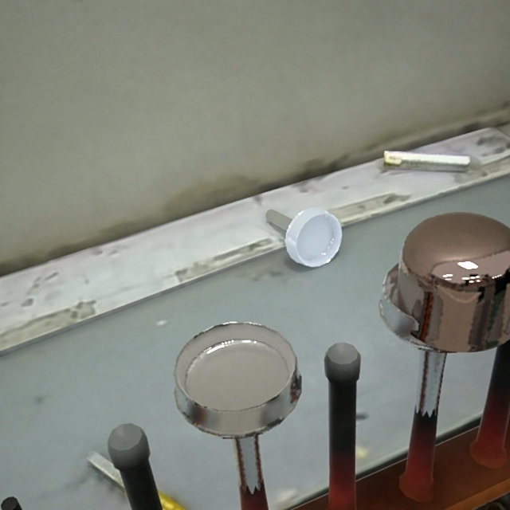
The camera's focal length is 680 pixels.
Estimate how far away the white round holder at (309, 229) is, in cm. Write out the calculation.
Physical span ≈ 4.9 cm
Edge pixels: (302, 211), (305, 265)
Apparent span = sqrt((305 - 302)^2 + (265 - 211)^2) = 54 px
Depth = focal length * physical span / apparent span = 680 * 4.9 / 54 = 61.7 cm
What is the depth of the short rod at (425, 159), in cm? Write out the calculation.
Physical span ≈ 8.9 cm
Edge pixels: (384, 158), (469, 162)
Apparent span = sqrt((469 - 384)^2 + (162 - 158)^2) = 85 px
Depth = focal length * physical span / apparent span = 680 * 8.9 / 85 = 71.2 cm
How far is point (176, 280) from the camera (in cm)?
61.8
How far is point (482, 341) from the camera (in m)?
0.29
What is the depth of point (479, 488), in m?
0.40
